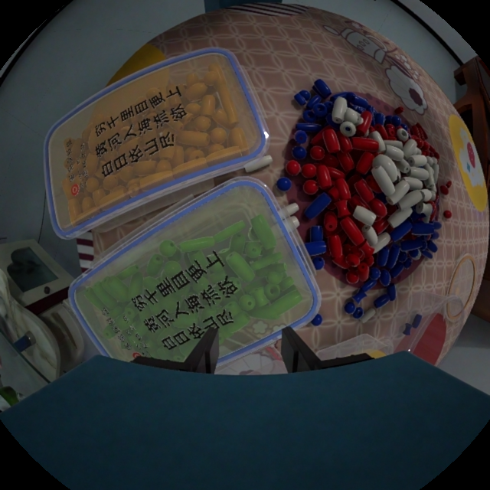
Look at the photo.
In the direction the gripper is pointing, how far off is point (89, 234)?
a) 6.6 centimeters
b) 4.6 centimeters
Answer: a) 6.6 centimeters
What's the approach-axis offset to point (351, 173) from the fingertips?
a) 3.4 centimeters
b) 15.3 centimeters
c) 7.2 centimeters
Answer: c) 7.2 centimeters
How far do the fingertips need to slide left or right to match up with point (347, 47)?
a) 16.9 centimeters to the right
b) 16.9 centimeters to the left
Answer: a) 16.9 centimeters to the right
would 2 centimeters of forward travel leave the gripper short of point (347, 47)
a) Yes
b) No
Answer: a) Yes
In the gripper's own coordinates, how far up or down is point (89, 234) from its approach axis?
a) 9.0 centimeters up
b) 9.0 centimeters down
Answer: a) 9.0 centimeters up
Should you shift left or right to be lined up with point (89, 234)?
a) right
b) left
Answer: b) left
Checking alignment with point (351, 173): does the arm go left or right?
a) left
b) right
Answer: b) right
